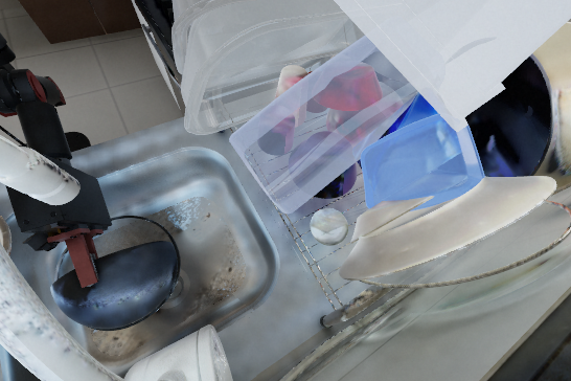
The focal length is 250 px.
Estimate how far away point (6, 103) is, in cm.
35.9
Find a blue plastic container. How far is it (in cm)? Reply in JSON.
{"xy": [448, 162], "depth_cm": 28.9}
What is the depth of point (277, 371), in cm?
39.1
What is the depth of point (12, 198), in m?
0.299
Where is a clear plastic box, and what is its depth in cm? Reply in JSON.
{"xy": [328, 144], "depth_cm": 32.9}
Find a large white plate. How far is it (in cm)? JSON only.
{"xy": [504, 200], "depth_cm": 23.6}
